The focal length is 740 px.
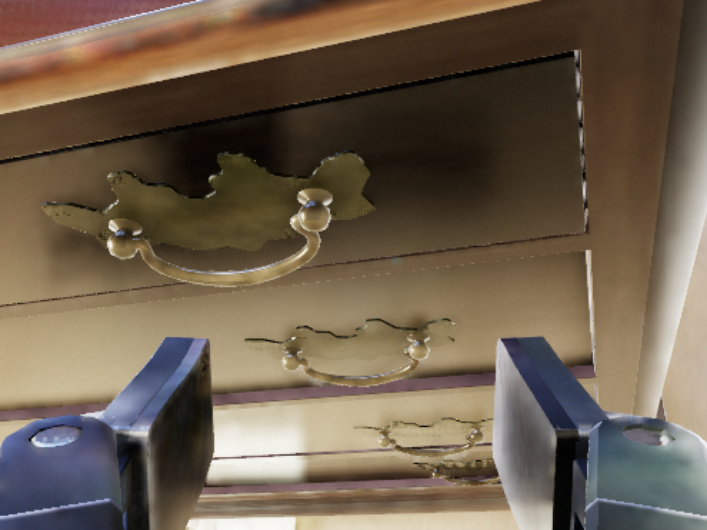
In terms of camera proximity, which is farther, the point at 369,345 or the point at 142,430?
the point at 369,345

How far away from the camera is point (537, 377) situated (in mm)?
103

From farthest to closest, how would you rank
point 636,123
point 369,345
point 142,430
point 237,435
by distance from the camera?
1. point 237,435
2. point 369,345
3. point 636,123
4. point 142,430

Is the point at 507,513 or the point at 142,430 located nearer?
the point at 142,430

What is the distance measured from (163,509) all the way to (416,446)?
47.5 centimetres

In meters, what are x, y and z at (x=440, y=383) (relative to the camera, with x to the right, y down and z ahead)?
(0.047, 0.064, 0.400)

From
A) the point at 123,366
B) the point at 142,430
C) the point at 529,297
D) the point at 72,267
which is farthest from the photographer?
the point at 123,366

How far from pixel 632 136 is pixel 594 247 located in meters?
0.064

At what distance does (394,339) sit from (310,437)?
21.0 cm

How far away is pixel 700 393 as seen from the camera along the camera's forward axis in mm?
816

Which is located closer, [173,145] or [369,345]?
[173,145]

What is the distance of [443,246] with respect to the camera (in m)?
0.242

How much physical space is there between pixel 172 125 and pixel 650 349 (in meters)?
0.248

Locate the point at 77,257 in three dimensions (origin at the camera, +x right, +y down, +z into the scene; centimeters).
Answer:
(-9.3, -0.2, 25.2)

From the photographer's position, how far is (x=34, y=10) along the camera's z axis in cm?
14.4

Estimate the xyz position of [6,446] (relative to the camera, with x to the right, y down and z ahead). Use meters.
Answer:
(-0.035, 0.018, 0.075)

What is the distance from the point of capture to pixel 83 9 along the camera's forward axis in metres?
0.140

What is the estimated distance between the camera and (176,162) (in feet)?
0.647

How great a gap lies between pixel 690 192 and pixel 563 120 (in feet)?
0.193

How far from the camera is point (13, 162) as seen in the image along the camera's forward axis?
19.8 cm

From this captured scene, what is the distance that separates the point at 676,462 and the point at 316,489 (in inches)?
28.16

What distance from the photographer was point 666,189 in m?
0.208

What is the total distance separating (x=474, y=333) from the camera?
337 mm
